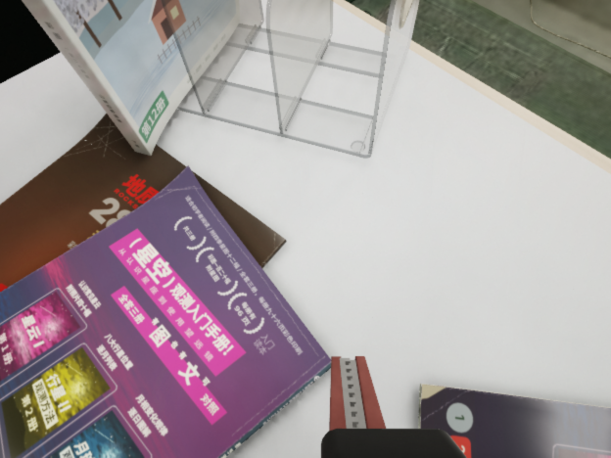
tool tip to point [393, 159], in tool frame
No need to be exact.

0.05 meters right, 0.06 meters up and 0.20 meters forward, gripper frame.

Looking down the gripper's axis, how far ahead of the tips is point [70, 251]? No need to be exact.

Approx. 0.14 meters.

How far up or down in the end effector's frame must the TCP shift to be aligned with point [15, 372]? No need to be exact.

For the arm to point straight at point [15, 372], its up/down shift in the end effector's frame is 0.06 meters down.

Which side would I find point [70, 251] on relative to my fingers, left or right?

Hmm, left.

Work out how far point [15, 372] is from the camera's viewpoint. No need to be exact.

It's about 0.24 meters away.

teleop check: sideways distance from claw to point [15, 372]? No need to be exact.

Around 0.21 meters left.

